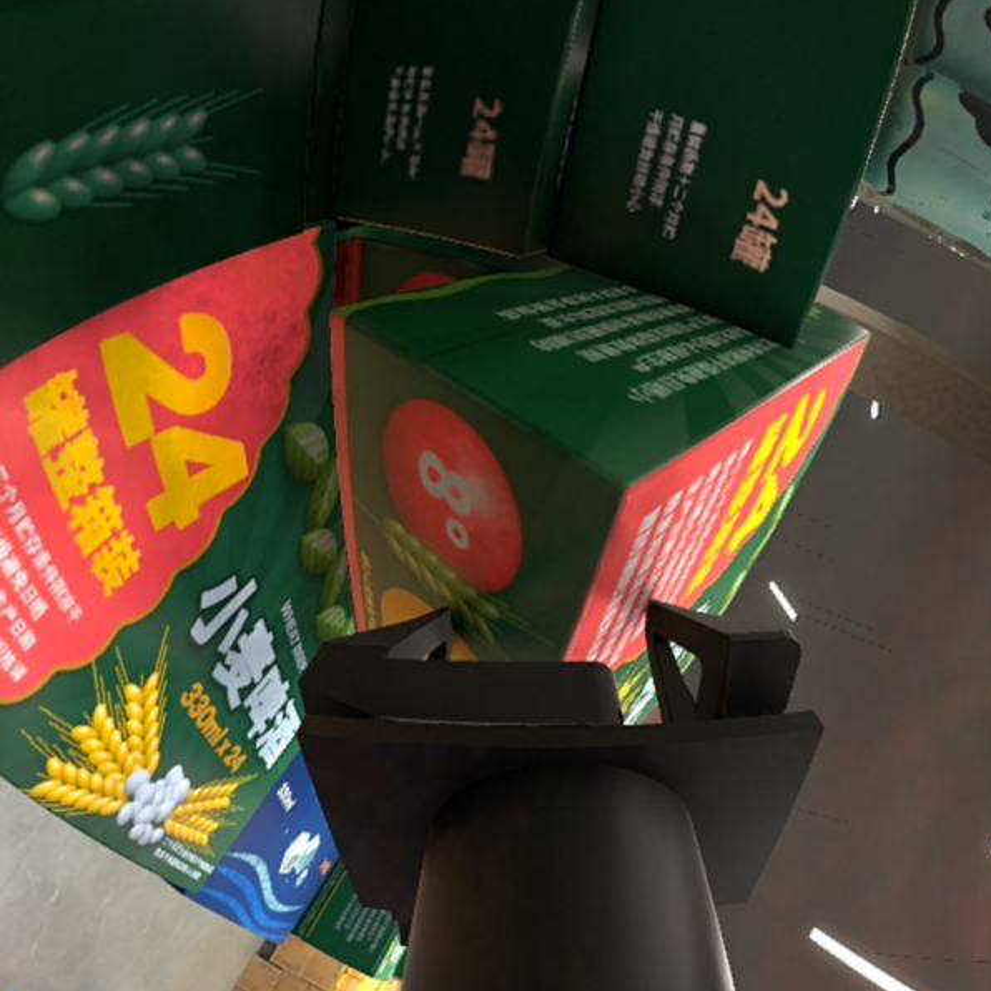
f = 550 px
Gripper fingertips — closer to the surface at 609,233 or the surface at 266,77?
The surface at 609,233.
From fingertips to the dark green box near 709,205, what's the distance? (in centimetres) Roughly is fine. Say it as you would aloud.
Eighteen centimetres.
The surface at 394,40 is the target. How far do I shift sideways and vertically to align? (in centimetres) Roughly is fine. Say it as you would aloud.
Left by seven centimetres; up by twenty-four centimetres.
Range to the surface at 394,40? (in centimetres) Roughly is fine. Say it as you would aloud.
Seventeen centimetres.
